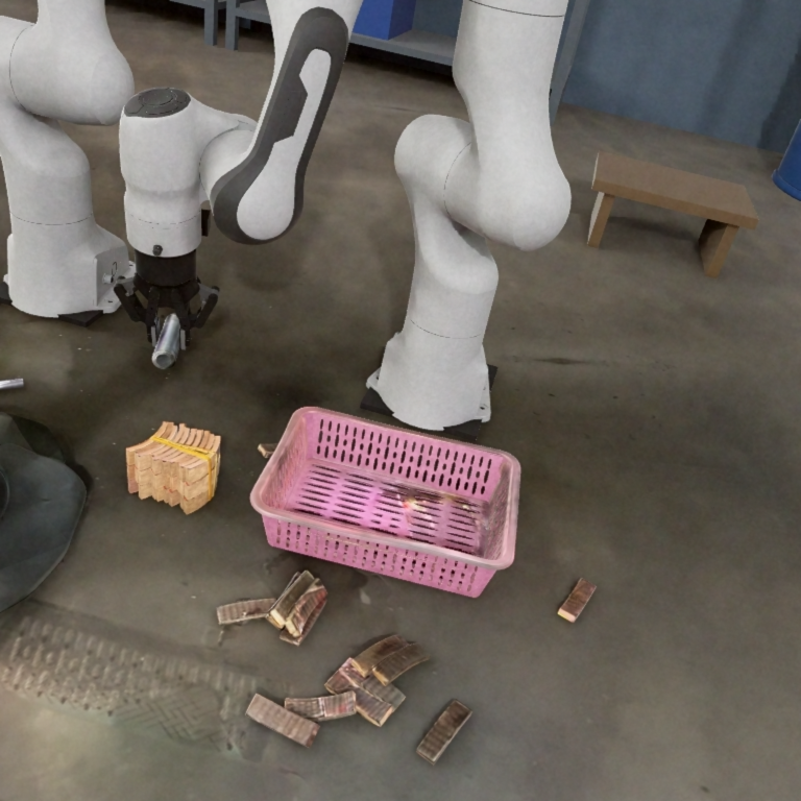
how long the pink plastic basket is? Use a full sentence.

The estimate for the length of the pink plastic basket is 28.3 cm.

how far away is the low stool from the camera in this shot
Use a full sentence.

From the viewpoint of this photo, the low stool is 172.1 cm away.

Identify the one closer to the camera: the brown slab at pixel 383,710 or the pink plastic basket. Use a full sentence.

Checking the brown slab at pixel 383,710 against the pink plastic basket, the one with less depth is the brown slab.

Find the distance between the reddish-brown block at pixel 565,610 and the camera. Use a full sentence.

The reddish-brown block at pixel 565,610 has a depth from the camera of 81.6 cm.

